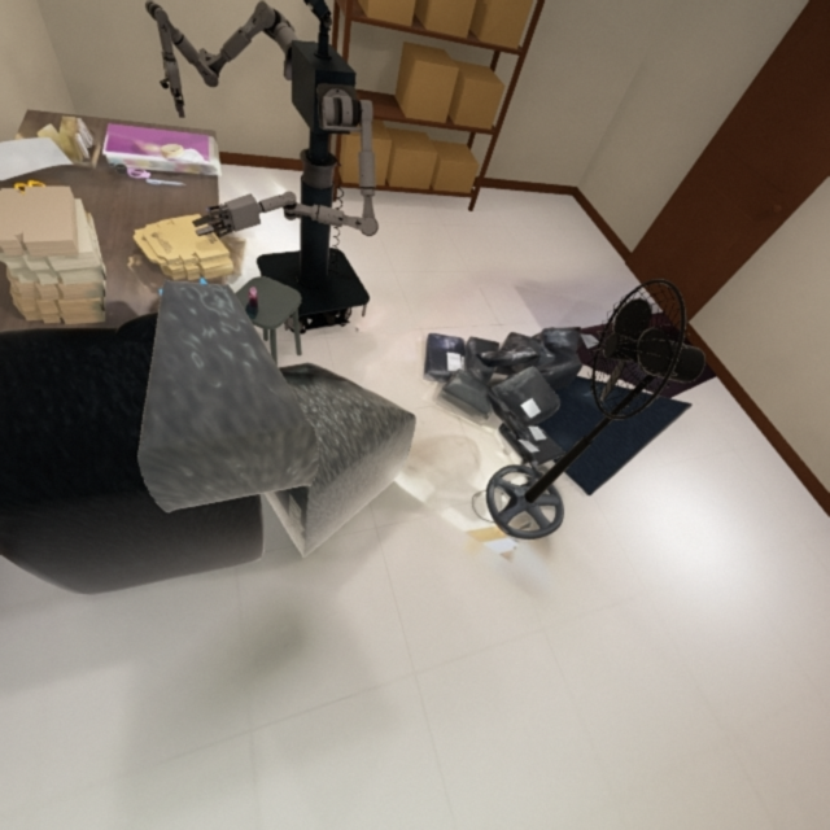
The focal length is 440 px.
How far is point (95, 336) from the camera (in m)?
1.239
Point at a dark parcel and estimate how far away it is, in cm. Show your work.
Pixel: (462, 392)
Edges: (444, 385), (487, 406)
Size in the image = √((487 - 444)² + (406 - 385)²) = 48 px
Real size ≈ 26.3 cm
Depth = focal length × real size / size in the image = 440 × 26.3 / 48 = 241.1 cm
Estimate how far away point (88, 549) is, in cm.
125.5
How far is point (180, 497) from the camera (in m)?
1.011
